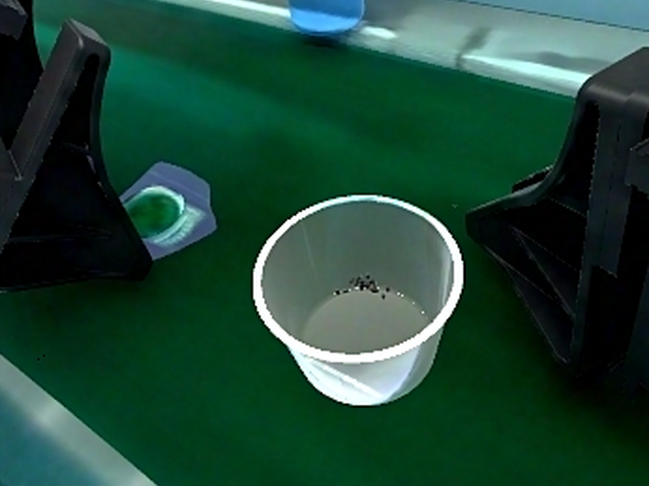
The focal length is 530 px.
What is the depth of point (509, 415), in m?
0.194
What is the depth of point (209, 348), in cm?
23.1
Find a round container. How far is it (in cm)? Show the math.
Location: (302, 267)
Edge pixels: (315, 386), (390, 198)
Size in the image = √((390 - 315)² + (386 - 198)²) = 202 px
Physical size ≈ 7.6 cm
Depth = focal length × physical size / size in the image = 530 × 7.6 / 202 = 19.9 cm
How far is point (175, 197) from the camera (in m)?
0.292
